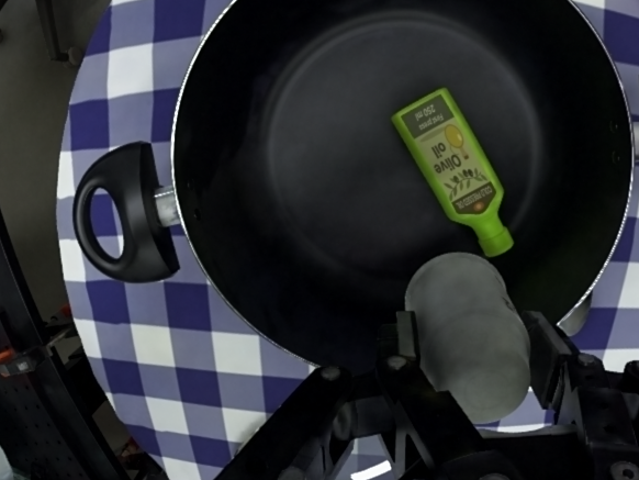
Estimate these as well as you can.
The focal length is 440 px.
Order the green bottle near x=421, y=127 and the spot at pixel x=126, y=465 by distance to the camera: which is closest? The green bottle near x=421, y=127.
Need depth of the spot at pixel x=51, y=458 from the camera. Around 43.6 centimeters.
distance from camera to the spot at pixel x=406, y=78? Around 29.2 centimeters.
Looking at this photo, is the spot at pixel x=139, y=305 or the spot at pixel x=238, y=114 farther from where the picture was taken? The spot at pixel x=139, y=305.
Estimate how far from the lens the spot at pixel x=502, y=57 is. Around 27.5 centimeters.
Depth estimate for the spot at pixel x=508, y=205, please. Around 30.0 centimeters.
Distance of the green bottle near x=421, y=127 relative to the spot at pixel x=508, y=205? Around 9.2 centimeters.
